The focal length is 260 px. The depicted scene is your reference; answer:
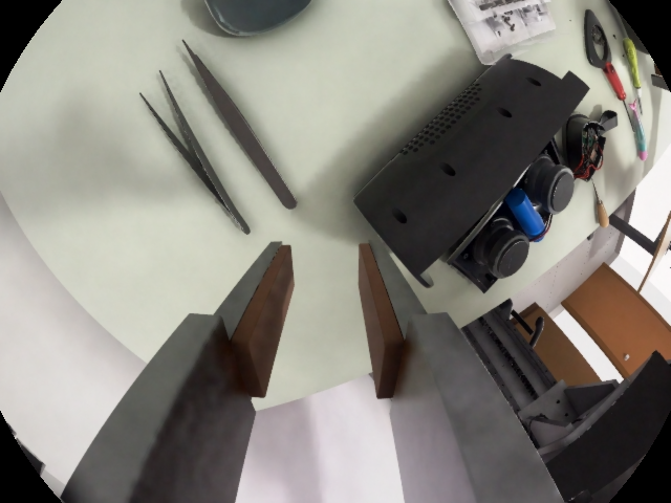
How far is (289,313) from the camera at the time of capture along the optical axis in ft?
0.689

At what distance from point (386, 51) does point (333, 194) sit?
9.8 centimetres

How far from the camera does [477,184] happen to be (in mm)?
105

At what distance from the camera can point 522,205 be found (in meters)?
0.158

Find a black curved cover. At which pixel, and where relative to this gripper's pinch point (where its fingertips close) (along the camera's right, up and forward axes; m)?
(438, 213), offset (0.052, 0.022, 0.030)

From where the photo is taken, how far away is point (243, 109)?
12.4cm

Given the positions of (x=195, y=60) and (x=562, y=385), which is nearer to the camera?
(x=195, y=60)

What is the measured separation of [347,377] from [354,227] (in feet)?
0.656

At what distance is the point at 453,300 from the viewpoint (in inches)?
9.58

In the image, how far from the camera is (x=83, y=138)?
10.1 centimetres

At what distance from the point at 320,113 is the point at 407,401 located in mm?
145

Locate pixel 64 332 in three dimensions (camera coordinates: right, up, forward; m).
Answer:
(-0.251, -0.075, 0.132)

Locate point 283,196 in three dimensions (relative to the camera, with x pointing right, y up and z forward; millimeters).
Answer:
(-32, 34, 154)

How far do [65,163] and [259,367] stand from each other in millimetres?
211

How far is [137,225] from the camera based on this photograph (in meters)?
0.144

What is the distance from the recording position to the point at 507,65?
0.104m

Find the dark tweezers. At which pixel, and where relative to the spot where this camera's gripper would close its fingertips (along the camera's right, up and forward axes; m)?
(284, 191), offset (-0.028, 0.041, 0.069)

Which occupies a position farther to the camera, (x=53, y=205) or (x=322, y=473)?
(x=322, y=473)

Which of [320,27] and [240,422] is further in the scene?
[320,27]
